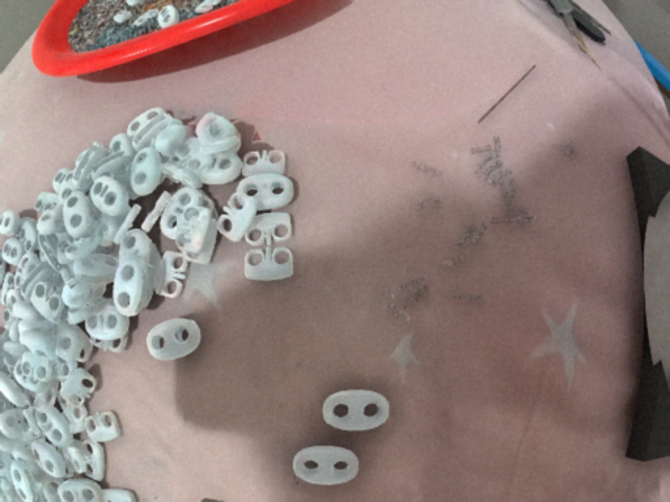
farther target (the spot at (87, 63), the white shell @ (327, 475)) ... The spot at (87, 63).
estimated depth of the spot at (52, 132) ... 6 inches.
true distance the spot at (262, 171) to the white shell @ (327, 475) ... 5 inches.
